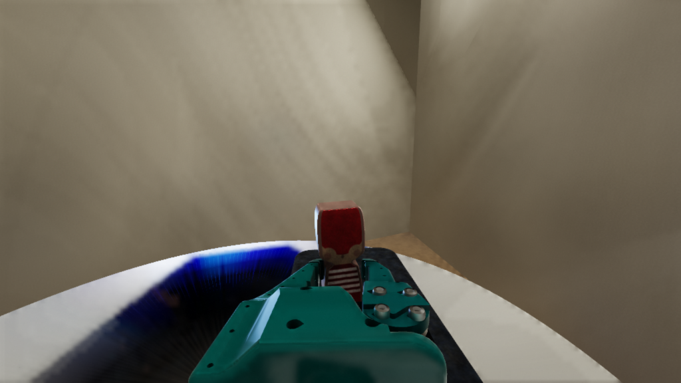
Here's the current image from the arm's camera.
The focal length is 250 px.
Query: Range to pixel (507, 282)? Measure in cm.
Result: 142.3 centimeters
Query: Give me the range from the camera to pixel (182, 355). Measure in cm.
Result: 26.4 centimeters
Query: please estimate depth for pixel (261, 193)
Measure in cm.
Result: 193.3 centimeters
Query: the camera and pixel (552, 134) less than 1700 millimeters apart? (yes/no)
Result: yes
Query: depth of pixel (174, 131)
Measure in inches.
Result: 63.4 inches
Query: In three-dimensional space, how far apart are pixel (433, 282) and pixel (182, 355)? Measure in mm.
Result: 349 millimeters
